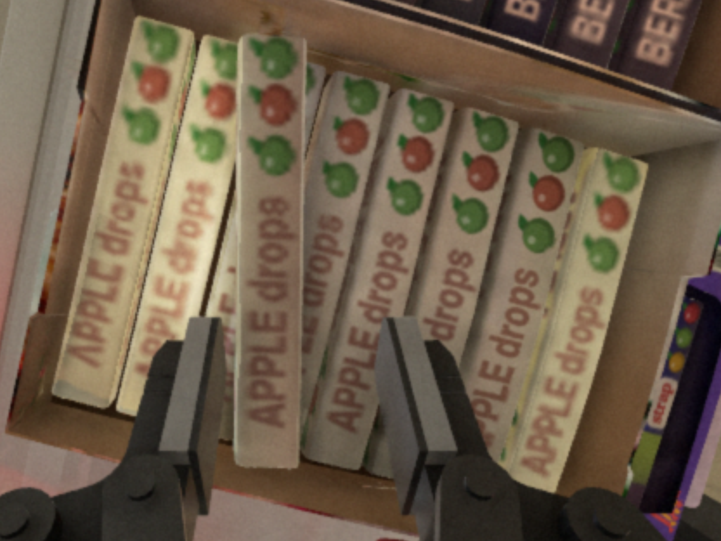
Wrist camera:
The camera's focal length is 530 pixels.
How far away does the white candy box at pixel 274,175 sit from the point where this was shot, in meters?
0.127 m
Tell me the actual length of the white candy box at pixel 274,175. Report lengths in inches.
4.1 in
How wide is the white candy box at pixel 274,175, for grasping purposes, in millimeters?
16 mm
